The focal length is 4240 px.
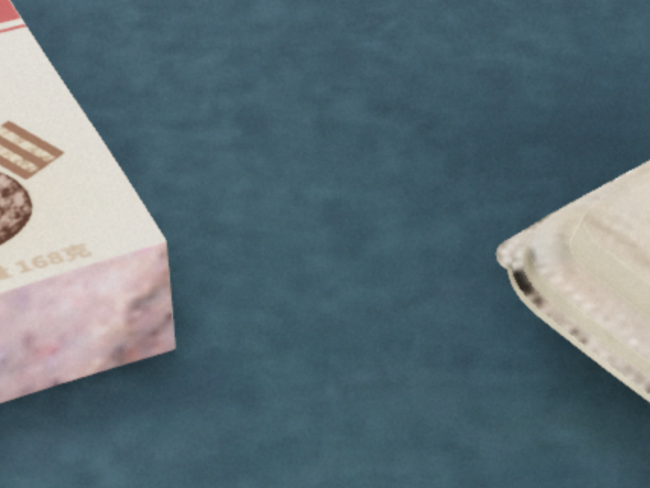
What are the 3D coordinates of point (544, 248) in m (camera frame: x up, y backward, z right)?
(-0.001, -1.304, 0.067)

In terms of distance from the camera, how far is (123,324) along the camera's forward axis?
1.308 metres

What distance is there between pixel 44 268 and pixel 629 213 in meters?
0.179

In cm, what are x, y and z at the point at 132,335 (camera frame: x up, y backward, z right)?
(-2.8, -131.3, -6.0)

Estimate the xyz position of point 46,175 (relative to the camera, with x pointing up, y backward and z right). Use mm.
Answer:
(21, -1319, -87)

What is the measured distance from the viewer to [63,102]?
1.347 metres

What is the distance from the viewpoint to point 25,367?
1.300 metres

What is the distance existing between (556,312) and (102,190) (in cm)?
14.6

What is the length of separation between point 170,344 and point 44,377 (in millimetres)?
43

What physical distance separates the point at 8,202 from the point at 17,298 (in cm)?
4.0

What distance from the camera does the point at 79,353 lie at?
4.289 ft

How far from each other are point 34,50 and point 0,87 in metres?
0.021

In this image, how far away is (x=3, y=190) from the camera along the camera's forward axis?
51.70 inches

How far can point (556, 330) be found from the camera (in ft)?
4.226

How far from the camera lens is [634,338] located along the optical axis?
4.176ft

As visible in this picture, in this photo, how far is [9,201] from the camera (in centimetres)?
130.9

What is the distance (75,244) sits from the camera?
1294 mm
